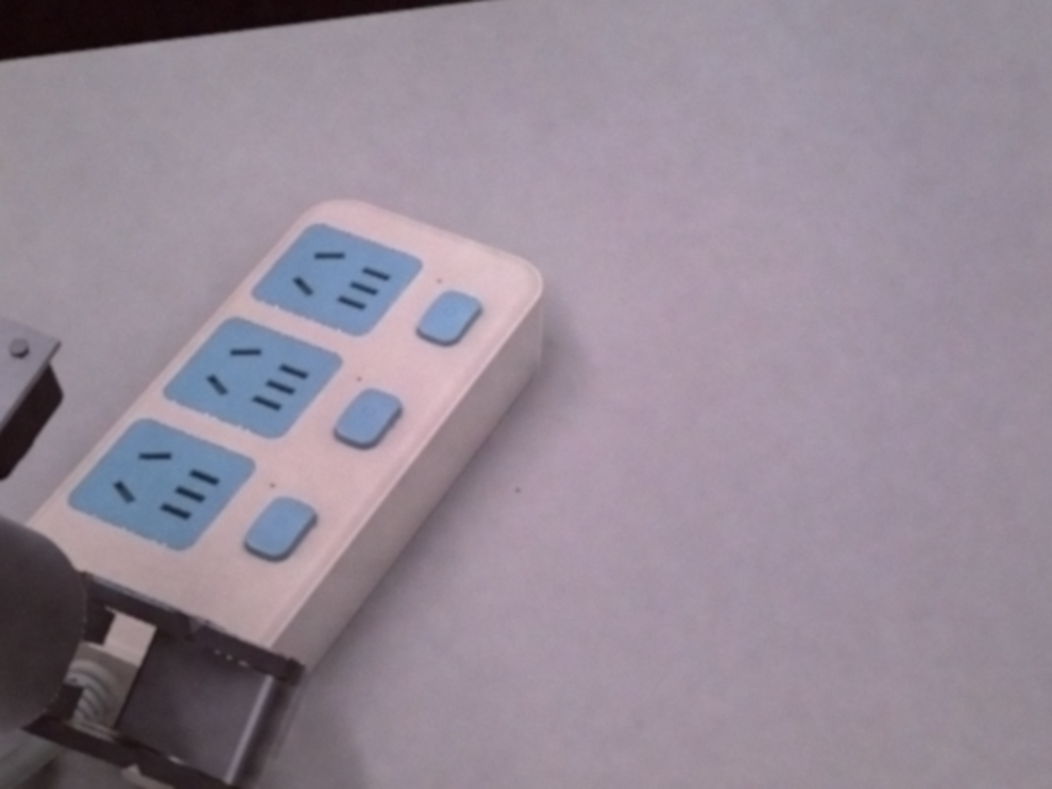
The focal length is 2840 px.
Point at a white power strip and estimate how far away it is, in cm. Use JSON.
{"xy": [360, 378], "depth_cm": 69.7}
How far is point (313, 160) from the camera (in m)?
0.807
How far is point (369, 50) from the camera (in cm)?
84.6
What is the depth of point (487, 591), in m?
0.684
